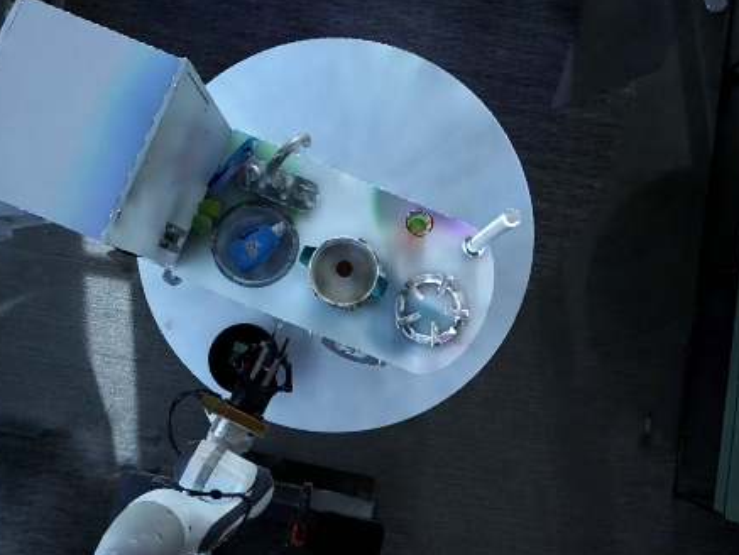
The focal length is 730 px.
For the log: distance between the point at (93, 109) and the white pot @ (318, 258)?
48.6 cm

Can you tell how far the white pot @ (318, 258) is from the camera?
135.3 cm

What is the distance between the camera and the white box @ (56, 122)?
101.3 cm

